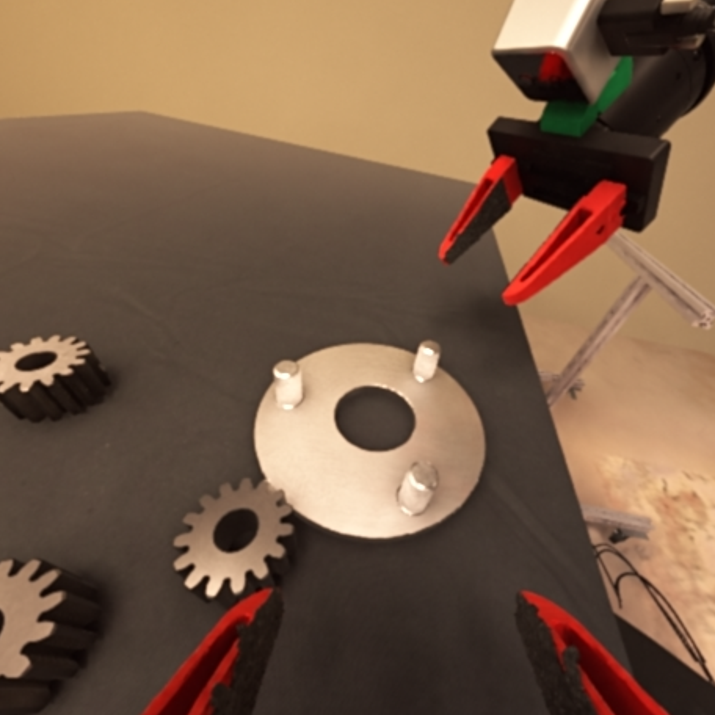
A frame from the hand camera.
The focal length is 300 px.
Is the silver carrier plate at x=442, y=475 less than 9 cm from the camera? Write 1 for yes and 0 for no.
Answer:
0
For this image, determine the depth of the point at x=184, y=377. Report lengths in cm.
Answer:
21.1 cm
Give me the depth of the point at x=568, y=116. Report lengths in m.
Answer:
0.150 m
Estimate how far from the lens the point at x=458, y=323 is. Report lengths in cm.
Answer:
28.1 cm
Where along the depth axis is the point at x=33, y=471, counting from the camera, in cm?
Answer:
16.2 cm
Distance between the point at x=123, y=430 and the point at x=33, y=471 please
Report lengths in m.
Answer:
0.035 m
